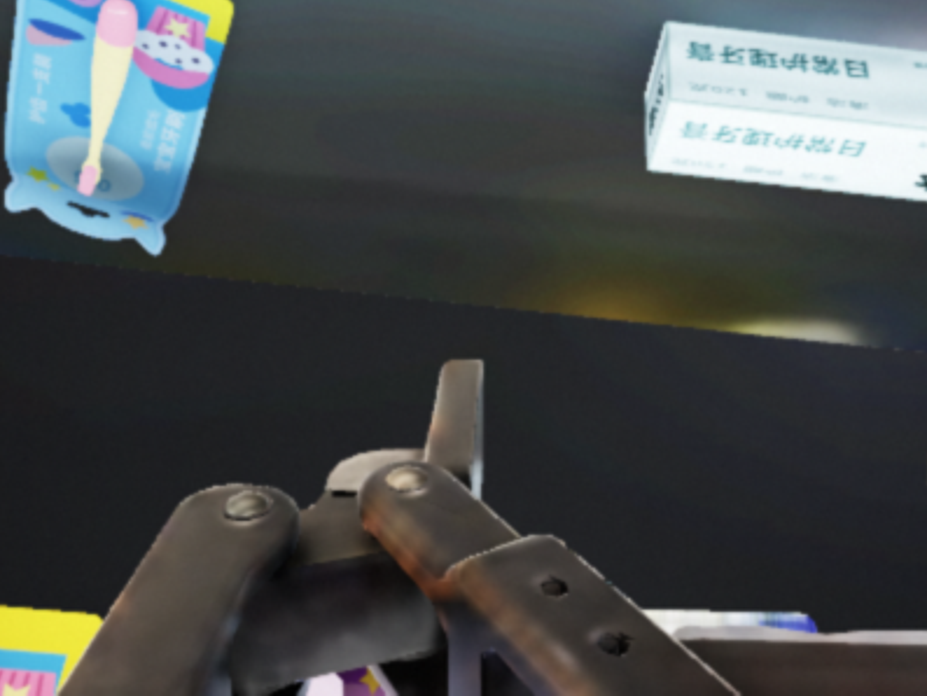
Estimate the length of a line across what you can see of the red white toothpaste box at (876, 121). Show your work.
Actual span ~ 6.0 cm
Opposite edges: (868, 193), (885, 47)
Apparent span = sqrt((885 - 868)**2 + (193 - 47)**2) = 147 px
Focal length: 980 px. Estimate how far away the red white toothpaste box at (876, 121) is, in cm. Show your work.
Distance from the camera = focal length * actual span / apparent span = 980 * 6.0 / 147 = 40.0 cm
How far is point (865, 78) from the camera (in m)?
0.40
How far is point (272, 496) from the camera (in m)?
0.11
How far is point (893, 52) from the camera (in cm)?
40.5
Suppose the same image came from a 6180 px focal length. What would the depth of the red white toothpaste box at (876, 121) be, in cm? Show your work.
Distance from the camera = focal length * actual span / apparent span = 6180 * 6.0 / 147 = 252.2 cm
